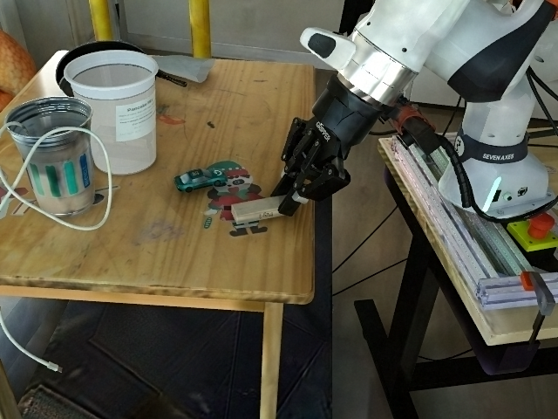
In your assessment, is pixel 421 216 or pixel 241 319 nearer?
pixel 421 216

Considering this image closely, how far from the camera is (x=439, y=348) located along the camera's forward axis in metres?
1.722

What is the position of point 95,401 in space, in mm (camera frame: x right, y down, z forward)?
(-359, 376, 1089)

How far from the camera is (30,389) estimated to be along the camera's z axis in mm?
1105

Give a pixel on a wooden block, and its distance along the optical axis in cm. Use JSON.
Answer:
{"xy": [255, 209], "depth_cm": 69.1}

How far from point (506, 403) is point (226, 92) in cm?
121.8

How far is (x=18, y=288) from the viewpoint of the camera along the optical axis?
67.5 cm

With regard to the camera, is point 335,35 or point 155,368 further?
point 155,368

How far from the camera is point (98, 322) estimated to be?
4.080 feet

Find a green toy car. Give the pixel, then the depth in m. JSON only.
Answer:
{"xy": [189, 184], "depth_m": 0.732}

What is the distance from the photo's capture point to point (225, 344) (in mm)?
1210

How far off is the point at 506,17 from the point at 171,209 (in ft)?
1.490

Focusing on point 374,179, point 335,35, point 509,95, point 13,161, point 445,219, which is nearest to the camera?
point 335,35

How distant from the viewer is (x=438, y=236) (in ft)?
3.573

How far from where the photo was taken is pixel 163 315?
4.156 feet

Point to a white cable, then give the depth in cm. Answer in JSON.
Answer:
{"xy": [28, 158], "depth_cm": 58.8}

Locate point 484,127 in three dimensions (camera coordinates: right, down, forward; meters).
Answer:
(0.359, -0.144, 0.973)

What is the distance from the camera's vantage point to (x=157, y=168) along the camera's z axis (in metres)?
0.779

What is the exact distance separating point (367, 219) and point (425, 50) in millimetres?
1643

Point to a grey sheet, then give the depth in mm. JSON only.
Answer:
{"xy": [195, 67], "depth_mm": 995}

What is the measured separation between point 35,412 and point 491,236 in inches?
36.48
